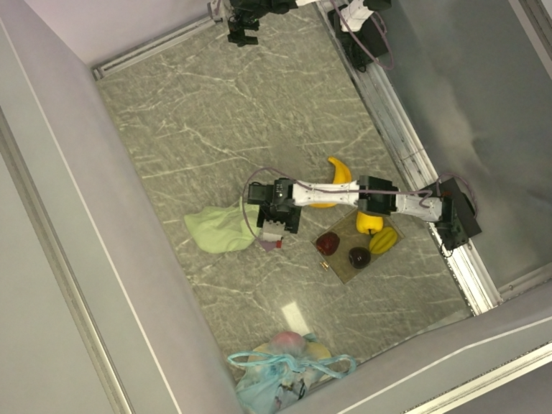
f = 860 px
The range from the camera to the spot at [304, 150] is 2.6 m.
The distance separating the spot at [125, 134] and the light blue bag at pixel [292, 354] is roughly 0.8 m.
The light blue bag at pixel [292, 354] appears at a camera distance of 2.4 m.
